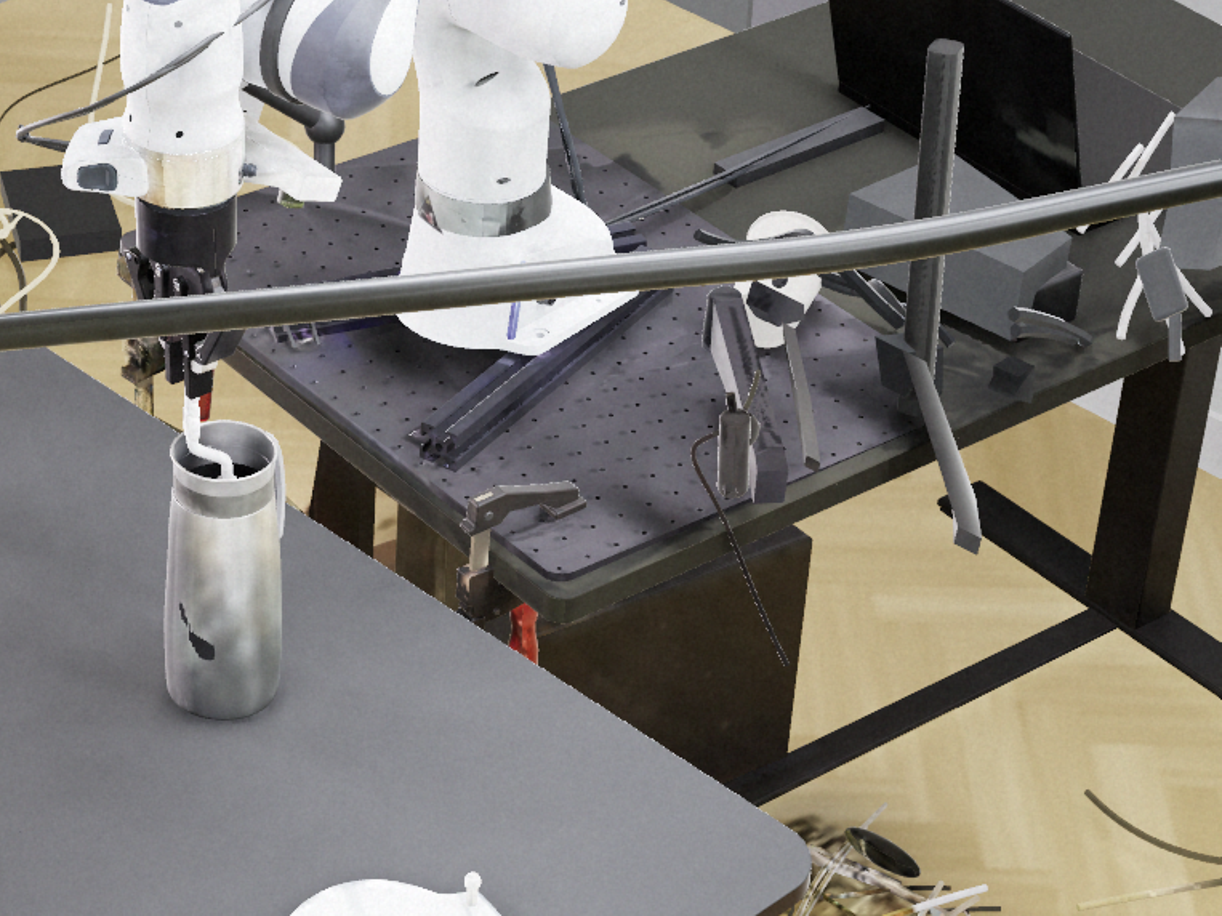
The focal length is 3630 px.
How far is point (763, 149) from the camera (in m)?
3.543
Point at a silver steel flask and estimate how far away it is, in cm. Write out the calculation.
Position in the image: (215, 561)
Opposite edges: (221, 720), (228, 419)
Apparent span = sqrt((228 - 221)^2 + (720 - 419)^2) = 301 px
Actual span: about 24.3 cm
Distance = focal length * actual span / apparent span = 3630 * 24.3 / 301 = 293.1 cm
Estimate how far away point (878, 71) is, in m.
3.586
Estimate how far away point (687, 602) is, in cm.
371.1
